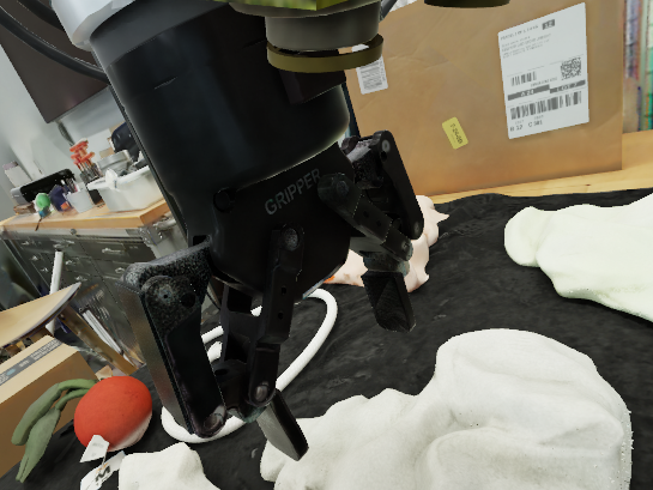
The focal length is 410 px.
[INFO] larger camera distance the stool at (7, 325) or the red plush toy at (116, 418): The stool.
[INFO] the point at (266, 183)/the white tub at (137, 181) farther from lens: The white tub at (137, 181).
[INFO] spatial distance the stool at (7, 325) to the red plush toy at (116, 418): 117 cm.
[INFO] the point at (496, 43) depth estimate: 64 cm.
